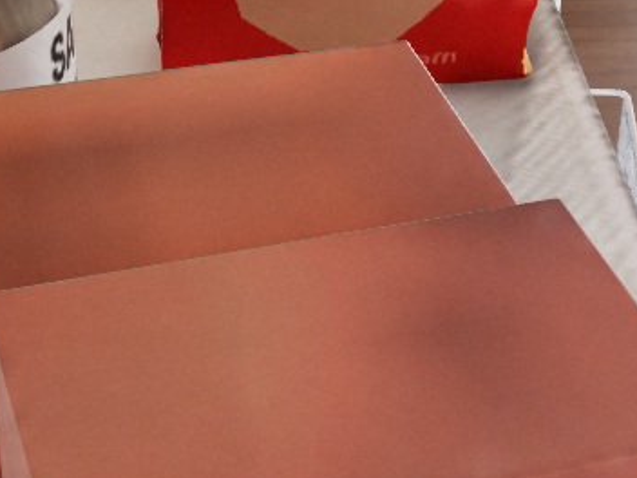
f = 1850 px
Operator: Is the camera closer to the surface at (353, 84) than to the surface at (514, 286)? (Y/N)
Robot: N.
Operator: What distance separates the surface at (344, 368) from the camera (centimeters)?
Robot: 28.4 centimeters.
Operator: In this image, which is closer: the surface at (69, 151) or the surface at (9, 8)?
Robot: The surface at (69, 151).
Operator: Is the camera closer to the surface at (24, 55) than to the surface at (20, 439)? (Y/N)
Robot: N.
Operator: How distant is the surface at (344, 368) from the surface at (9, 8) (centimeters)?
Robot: 20.7 centimeters.
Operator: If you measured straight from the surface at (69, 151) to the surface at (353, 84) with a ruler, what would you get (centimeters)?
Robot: 6.1 centimeters.
